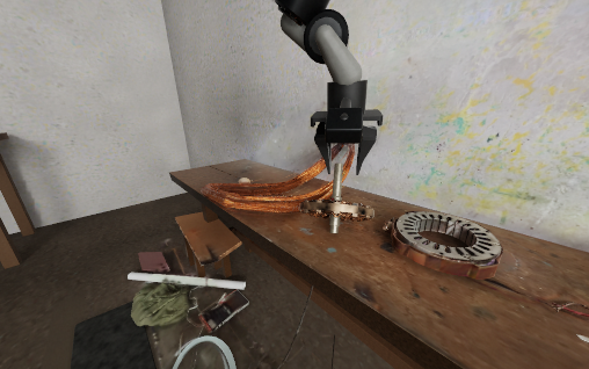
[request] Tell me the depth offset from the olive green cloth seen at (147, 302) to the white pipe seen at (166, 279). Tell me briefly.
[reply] About 127 mm further away.
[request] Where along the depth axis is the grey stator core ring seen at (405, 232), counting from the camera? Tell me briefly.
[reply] Close to 344 mm.
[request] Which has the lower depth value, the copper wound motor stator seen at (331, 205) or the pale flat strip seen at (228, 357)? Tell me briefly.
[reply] It looks like the copper wound motor stator is nearer.
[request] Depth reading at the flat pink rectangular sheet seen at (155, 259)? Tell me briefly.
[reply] I'd estimate 1085 mm.
